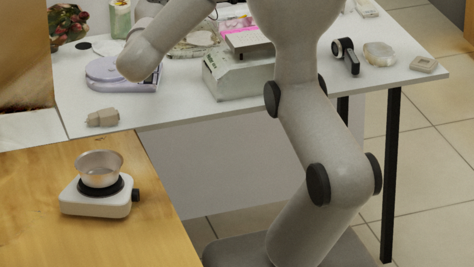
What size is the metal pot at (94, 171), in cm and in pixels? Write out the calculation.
Real size ≈ 10.7 cm
Opposite edges: (75, 168), (120, 168)
Size in the image = 120 - 75 = 45 px
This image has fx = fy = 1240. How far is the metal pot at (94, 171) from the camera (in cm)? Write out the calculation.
Depth = focal length * real size / size in the image = 1240 * 10.7 / 45 = 294.8 cm
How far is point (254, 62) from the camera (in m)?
3.507
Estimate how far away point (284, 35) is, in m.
3.244
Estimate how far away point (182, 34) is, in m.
3.164
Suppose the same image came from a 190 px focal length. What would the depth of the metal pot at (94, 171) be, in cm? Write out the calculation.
Depth = focal length * real size / size in the image = 190 * 10.7 / 45 = 45.2 cm
